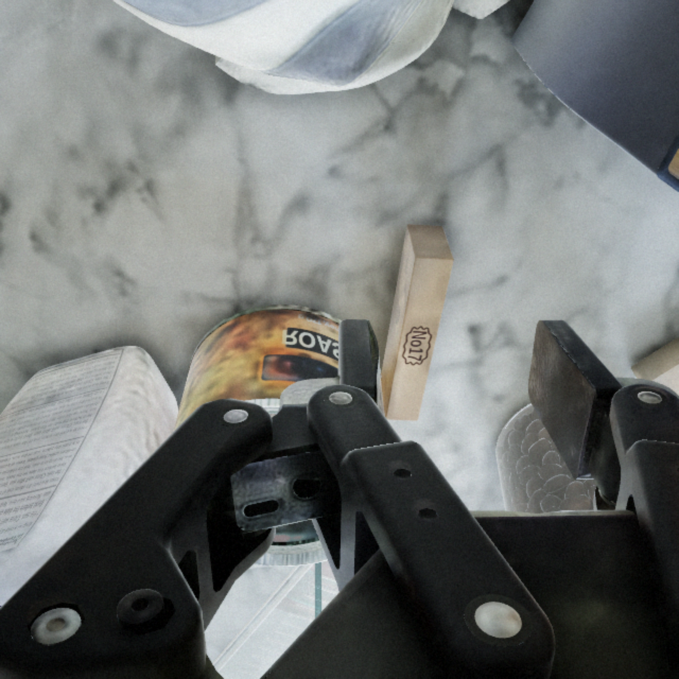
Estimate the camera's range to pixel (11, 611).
7.7 cm
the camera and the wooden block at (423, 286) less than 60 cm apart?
Yes
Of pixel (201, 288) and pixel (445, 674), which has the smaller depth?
Pixel (445, 674)
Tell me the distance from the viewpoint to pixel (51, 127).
23.7 cm
